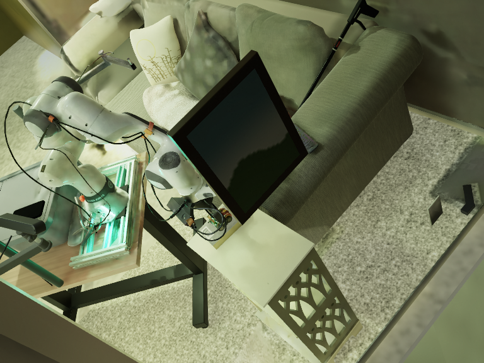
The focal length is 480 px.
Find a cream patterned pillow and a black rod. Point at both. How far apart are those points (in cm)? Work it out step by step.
Cream patterned pillow: pixel (160, 56), depth ≈ 292.2 cm
Black rod: pixel (367, 9), depth ≈ 206.0 cm
Gap across the image ≈ 104.4 cm
Depth gap = 292.2 − 206.0 = 86.2 cm
Total distance = √(gap across the image² + depth gap²) = √(104.4² + 86.2²) = 135.4 cm
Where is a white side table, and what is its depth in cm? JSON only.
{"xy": [268, 250], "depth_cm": 159.1}
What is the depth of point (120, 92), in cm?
335.6
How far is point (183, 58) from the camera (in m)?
2.755
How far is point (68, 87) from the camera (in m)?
1.503
